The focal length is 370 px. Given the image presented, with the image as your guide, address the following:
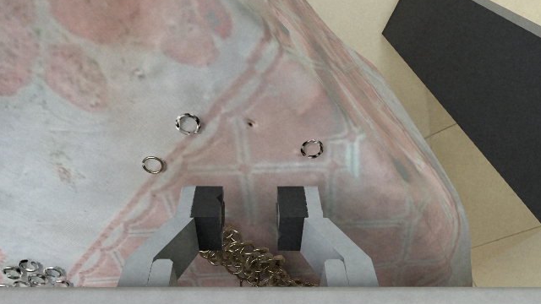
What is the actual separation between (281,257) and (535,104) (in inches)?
15.70

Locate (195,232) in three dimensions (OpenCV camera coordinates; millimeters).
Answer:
(-25, 27, 121)

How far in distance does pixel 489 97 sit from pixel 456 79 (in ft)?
0.266

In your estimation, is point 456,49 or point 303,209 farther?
point 456,49

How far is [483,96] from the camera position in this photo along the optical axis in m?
0.505

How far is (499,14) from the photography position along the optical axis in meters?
0.520

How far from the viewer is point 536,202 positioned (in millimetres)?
395

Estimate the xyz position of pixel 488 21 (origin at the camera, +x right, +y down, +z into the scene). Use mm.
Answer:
(307, -185, 535)

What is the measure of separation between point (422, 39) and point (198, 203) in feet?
2.224

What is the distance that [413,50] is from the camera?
27.75 inches

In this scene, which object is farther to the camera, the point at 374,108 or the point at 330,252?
the point at 374,108

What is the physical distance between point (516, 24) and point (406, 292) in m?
0.525

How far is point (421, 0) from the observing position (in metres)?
0.725

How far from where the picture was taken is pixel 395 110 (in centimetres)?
26.8

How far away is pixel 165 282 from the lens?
0.318 ft

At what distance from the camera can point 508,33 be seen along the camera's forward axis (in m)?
0.493

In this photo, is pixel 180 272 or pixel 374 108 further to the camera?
pixel 374 108
